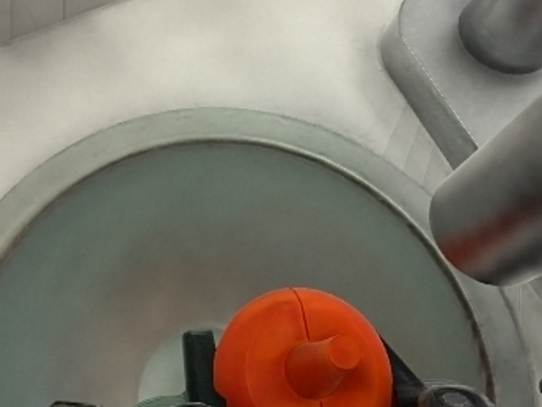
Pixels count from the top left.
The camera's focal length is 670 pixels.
Prompt: Depth reading at the faucet handle at <523, 41> (centimeters)? No need to be exact. Digits only.
Response: 20

Prompt: What's the distance to the spot at <470, 222> from the camera position (centimeters)? No need to be exact. Digits only.
Response: 10

Prompt: The spot at <154, 57> — depth (centimeters)? No need to be exact. Digits only.
Response: 21

Prompt: Between the faucet handle at <523, 41> and the spot at <470, 222>, how far is it (centimeters)? No need to be exact. Digits only.
Response: 12

Prompt: The spot at <275, 335> vs the spot at <63, 167>, which is nearer the lens?
Response: spot at <275, 335>

